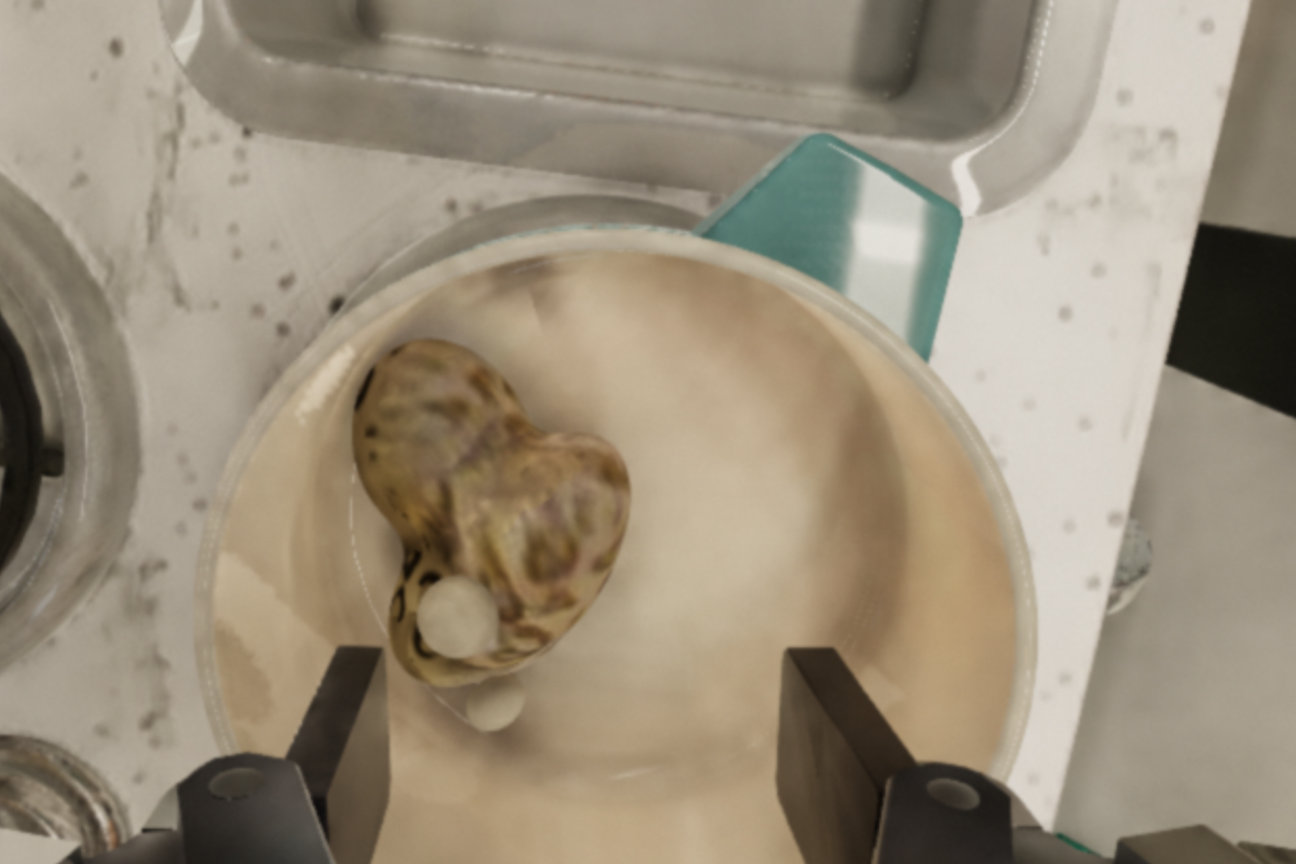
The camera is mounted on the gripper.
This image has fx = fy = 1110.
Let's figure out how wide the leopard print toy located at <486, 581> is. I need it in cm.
4.9 cm

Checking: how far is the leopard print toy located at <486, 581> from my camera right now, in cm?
18.6 cm

